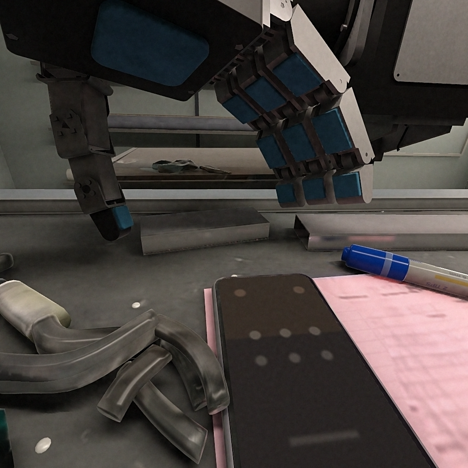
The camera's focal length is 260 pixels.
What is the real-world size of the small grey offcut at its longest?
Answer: about 12.3 centimeters
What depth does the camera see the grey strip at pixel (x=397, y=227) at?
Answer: about 26.0 centimeters
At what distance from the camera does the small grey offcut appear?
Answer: about 23.9 centimeters
